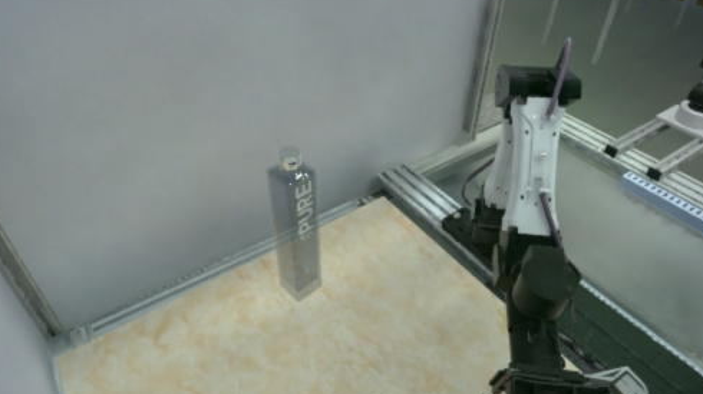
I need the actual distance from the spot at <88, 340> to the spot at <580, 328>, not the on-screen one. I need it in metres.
0.849 m
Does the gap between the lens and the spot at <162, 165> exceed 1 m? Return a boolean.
false
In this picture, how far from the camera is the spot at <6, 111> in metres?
0.663 m
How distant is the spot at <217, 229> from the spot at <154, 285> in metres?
0.169 m
